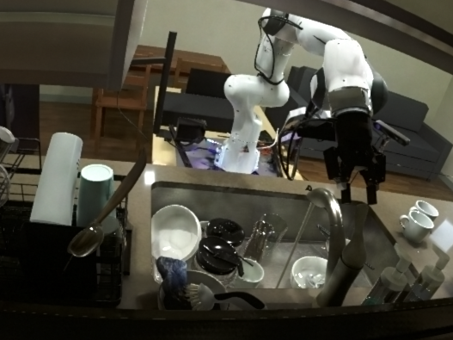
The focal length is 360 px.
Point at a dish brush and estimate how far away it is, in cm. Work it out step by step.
Location: (242, 299)
Endpoints: (185, 296), (255, 296)
Apparent size = 255 - 185 = 70 px
True size ~ 12.4 cm
Distance = focal length * true size / apparent size = 360 * 12.4 / 70 = 63.8 cm
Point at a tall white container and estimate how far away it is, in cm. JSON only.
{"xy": [60, 157], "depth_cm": 63.8}
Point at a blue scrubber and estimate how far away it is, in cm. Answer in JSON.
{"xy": [175, 291], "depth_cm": 60.7}
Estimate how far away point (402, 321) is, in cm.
69.0
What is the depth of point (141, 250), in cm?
75.2
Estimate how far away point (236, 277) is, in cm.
95.3
